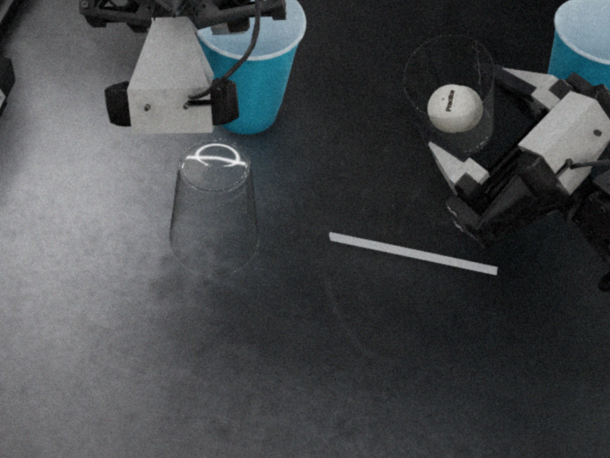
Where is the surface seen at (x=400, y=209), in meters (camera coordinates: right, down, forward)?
(0.083, -0.017, 0.950)

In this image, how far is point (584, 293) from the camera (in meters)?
0.910

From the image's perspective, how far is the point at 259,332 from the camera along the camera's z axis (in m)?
0.865

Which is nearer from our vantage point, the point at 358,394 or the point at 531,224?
the point at 358,394

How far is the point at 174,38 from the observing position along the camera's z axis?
76.0 centimetres

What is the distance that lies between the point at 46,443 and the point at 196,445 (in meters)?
0.107

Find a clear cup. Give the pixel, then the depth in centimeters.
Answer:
(205, 179), 83.1 centimeters

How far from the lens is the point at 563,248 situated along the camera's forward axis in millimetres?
937

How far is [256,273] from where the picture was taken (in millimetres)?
899

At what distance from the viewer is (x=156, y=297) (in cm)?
87.7

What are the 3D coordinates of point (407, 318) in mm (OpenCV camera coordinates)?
(83, 73, 883)

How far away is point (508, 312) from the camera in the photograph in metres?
0.893

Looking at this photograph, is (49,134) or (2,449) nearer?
(2,449)

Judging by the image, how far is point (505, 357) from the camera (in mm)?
867

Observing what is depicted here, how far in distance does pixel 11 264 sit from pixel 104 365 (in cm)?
12.2

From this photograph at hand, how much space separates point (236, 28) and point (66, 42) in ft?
0.900

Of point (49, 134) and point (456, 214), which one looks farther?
point (49, 134)

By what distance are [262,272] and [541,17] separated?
43.4 cm
